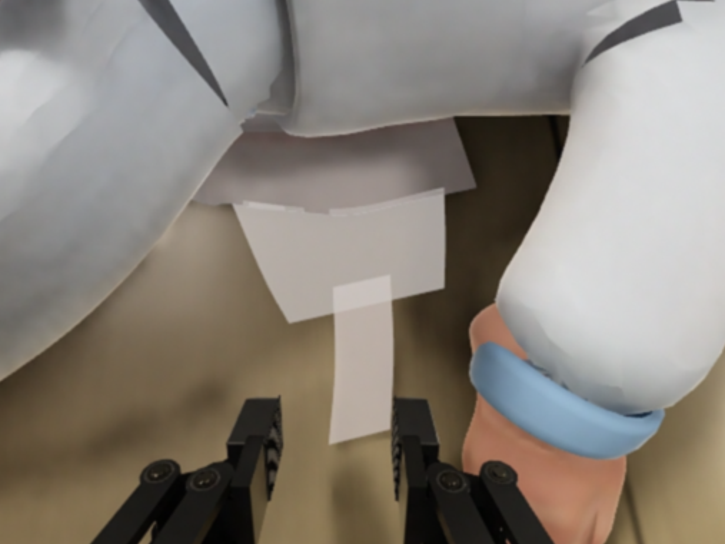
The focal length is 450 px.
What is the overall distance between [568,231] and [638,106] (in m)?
0.032

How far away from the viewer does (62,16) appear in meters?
0.085

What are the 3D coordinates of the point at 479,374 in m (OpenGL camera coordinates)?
(0.032, -0.028, -0.123)

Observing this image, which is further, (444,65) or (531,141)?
(531,141)

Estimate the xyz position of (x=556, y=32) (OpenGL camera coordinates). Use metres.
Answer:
(0.048, 0.059, -0.109)

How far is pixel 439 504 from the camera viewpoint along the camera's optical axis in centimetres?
8.2

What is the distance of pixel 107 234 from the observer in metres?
0.110

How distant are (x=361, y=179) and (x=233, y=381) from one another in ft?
0.295

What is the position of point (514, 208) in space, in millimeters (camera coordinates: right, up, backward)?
(60, 25, -177)

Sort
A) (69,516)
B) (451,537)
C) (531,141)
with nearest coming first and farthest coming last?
1. (451,537)
2. (69,516)
3. (531,141)

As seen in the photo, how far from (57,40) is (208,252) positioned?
0.305ft

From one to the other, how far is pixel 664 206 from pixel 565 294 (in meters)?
0.029

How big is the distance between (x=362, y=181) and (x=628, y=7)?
10.0 centimetres

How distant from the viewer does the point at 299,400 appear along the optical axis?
0.511ft

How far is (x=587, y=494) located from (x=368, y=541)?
68 mm

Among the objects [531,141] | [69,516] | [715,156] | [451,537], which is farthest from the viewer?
[531,141]

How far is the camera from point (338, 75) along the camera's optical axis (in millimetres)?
112

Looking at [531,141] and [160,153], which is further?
[531,141]

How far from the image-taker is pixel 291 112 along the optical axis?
0.442 feet

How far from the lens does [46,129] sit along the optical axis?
0.091 metres

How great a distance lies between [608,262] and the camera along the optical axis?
0.343 feet

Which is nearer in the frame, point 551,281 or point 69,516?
point 551,281

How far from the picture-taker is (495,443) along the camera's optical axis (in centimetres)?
12.5
